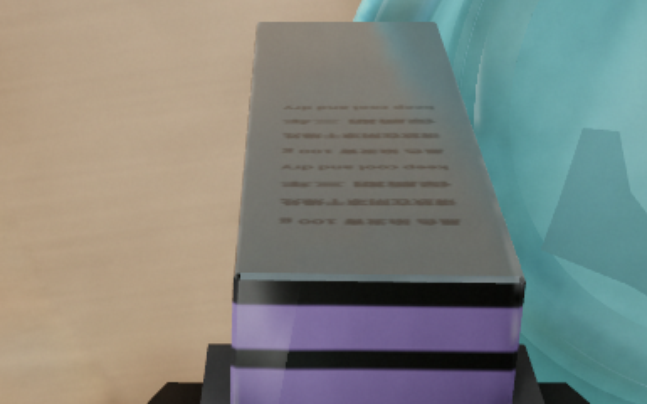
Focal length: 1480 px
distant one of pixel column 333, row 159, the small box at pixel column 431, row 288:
pixel column 333, row 159
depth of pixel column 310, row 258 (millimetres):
169
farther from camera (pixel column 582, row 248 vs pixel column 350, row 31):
pixel column 582, row 248
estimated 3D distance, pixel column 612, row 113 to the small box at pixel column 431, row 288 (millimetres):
216
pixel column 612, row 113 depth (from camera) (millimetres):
371
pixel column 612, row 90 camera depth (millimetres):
369
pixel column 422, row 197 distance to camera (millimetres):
186
